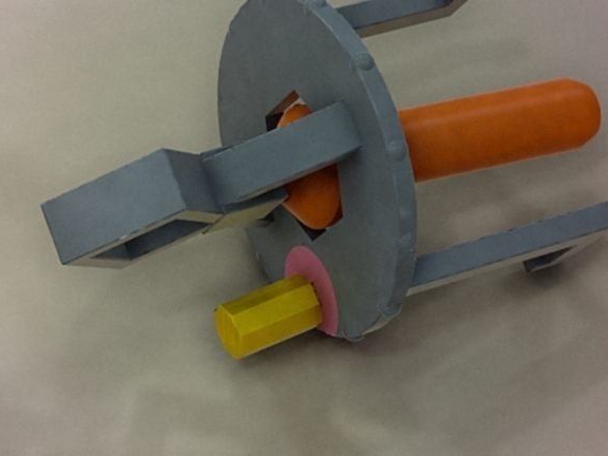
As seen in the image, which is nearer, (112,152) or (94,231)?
(94,231)

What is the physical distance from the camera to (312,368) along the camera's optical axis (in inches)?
20.40

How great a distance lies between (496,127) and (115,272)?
0.255 ft

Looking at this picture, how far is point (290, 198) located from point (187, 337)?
0.124 feet

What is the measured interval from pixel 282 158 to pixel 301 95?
0.055ft

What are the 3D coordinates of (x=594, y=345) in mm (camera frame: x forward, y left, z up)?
(520, -53, -22)

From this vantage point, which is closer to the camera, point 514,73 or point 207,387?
point 207,387

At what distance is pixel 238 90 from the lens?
1.718ft

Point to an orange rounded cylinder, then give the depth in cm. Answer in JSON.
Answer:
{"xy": [435, 154], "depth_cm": 51.5}

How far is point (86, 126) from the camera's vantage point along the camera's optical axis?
56.3 cm

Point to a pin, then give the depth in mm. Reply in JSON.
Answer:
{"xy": [292, 317], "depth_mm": 512}

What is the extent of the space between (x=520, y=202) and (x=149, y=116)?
0.254 feet

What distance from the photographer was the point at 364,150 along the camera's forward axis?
1.597 feet

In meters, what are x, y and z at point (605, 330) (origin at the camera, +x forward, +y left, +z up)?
(0.522, -0.056, -0.019)

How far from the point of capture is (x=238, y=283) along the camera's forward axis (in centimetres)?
53.3

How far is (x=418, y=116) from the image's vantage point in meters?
0.515

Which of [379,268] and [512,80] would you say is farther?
[512,80]

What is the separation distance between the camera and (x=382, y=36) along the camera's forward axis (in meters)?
0.578

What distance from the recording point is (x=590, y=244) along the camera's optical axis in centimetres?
53.7
